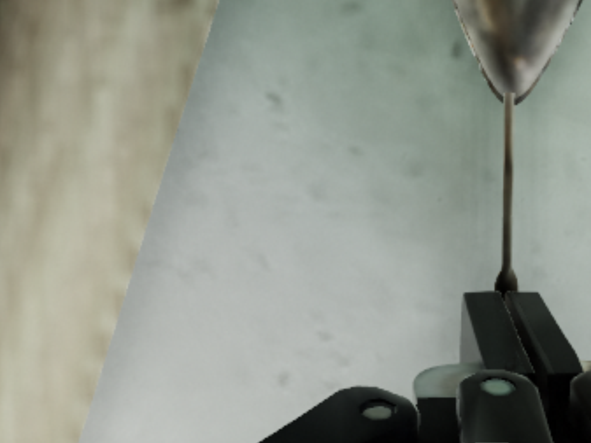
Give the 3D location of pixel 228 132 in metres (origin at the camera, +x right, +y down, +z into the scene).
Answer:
(-0.014, -0.019, 0.176)

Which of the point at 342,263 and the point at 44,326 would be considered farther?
the point at 342,263

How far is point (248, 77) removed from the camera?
0.568ft

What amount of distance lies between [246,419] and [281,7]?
0.091m

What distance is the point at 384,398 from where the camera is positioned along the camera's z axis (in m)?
0.119

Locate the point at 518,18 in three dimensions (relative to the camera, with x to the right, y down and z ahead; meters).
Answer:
(0.041, -0.038, 0.150)

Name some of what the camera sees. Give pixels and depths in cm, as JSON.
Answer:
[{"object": "beige tapered cylinder", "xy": [25, 316], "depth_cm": 14.3}]

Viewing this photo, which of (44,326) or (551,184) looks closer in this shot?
(44,326)

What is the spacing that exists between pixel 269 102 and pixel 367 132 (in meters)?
0.021

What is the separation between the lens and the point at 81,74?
13.4cm

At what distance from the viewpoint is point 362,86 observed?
0.174 m

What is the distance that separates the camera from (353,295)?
0.609ft

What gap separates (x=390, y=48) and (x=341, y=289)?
0.054 m

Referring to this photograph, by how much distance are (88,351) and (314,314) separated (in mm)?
52

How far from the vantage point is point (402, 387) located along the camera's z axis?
7.55 inches

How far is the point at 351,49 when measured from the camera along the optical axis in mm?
172

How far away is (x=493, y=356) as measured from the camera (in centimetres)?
13.6
